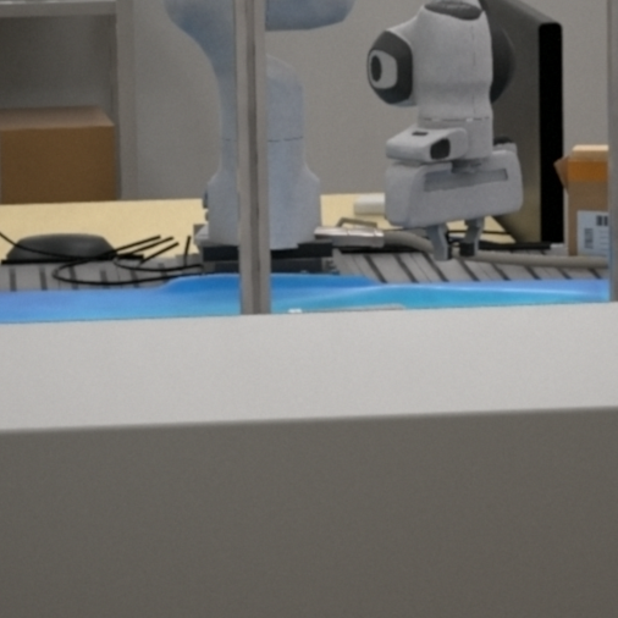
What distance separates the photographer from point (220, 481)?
269.2 centimetres

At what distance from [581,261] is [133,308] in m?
0.624

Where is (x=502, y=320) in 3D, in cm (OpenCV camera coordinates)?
(16.0, 1.0, 307.4)

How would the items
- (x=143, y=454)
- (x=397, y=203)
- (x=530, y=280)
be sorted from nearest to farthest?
(x=143, y=454) < (x=397, y=203) < (x=530, y=280)

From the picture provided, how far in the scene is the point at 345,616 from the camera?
2.717m

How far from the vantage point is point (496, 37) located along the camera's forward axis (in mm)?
4389

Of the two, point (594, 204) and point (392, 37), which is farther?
point (594, 204)

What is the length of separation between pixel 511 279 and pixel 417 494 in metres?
2.145

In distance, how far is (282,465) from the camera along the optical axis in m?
2.694

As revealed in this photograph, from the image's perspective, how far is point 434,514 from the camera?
8.892ft

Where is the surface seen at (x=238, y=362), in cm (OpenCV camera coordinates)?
(-5.5, 4.2, 291.3)

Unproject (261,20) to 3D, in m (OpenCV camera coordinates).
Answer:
(-0.048, -0.292, 3.758)

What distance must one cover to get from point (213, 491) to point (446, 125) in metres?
1.634

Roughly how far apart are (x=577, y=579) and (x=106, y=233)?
111.30 inches

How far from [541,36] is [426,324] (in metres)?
2.113

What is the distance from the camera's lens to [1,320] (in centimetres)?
459.8

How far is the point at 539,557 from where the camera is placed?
272.3cm

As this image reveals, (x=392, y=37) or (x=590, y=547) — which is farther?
(x=392, y=37)

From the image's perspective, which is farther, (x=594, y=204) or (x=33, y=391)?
(x=594, y=204)

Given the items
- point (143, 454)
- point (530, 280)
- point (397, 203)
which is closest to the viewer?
point (143, 454)

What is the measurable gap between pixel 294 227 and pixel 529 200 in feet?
1.791

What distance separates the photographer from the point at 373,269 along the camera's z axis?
499.9cm

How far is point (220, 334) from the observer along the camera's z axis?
9.971ft
